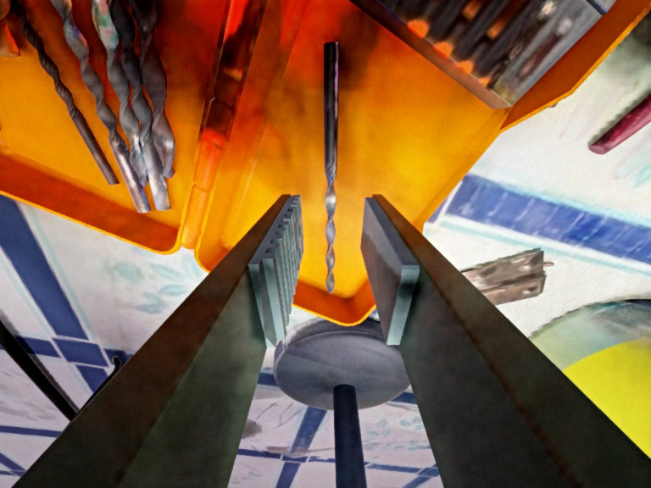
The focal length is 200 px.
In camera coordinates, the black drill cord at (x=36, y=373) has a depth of 193mm.
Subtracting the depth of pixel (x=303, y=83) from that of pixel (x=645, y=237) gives 36mm.
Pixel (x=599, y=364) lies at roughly 129mm from the camera.
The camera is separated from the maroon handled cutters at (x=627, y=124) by 89mm.
